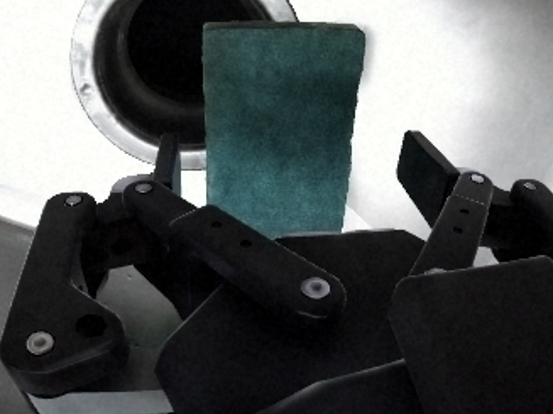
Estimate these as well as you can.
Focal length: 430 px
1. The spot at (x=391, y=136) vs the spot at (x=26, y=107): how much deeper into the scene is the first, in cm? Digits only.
3.7
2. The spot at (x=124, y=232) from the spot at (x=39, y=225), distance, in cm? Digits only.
2.3
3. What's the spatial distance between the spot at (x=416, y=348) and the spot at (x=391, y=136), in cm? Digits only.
19.5
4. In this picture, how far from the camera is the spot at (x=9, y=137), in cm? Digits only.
19.0
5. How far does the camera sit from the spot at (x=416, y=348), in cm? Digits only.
4.0
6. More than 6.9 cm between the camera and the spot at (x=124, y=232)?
yes
